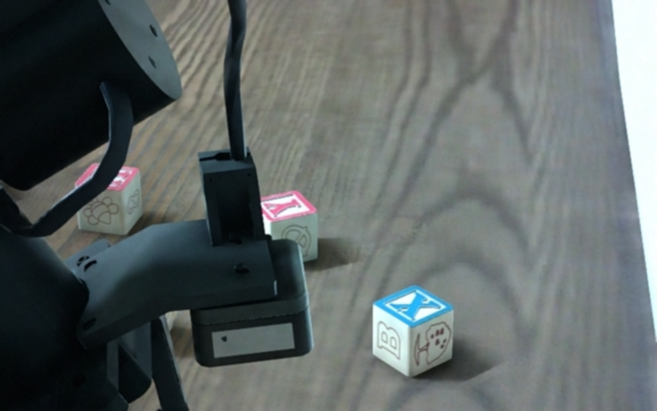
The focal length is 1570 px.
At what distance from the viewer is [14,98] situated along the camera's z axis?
18.62 inches

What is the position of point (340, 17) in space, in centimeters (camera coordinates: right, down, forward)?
(1.0, -14.9, 124.6)

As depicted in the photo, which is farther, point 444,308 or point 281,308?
point 444,308

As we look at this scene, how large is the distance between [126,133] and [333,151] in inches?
21.96

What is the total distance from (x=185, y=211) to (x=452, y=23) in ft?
1.209

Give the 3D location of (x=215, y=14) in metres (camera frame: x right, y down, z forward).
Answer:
(-0.091, -0.153, 1.255)

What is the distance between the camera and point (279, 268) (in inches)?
21.01

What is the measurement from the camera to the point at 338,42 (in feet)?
3.931

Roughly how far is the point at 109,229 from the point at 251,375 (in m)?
0.175

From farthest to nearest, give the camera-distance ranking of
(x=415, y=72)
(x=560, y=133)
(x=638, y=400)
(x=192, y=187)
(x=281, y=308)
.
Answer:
(x=415, y=72) → (x=560, y=133) → (x=192, y=187) → (x=638, y=400) → (x=281, y=308)

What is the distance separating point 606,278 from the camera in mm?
874

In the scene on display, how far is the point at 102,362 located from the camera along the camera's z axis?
1.672 ft

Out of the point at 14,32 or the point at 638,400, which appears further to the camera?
the point at 638,400

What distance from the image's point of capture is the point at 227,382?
0.784m

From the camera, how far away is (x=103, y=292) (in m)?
0.534

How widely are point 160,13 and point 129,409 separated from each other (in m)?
0.557

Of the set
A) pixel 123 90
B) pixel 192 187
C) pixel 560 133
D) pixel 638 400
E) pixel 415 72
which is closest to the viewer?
pixel 123 90

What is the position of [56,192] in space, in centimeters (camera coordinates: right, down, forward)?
(-16.9, -0.8, 97.3)

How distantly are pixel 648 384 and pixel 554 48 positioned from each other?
45.5cm

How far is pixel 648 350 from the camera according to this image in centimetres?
80.8

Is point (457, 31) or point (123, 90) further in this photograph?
point (457, 31)

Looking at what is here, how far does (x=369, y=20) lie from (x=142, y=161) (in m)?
0.297

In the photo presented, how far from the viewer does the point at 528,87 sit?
1.117 meters
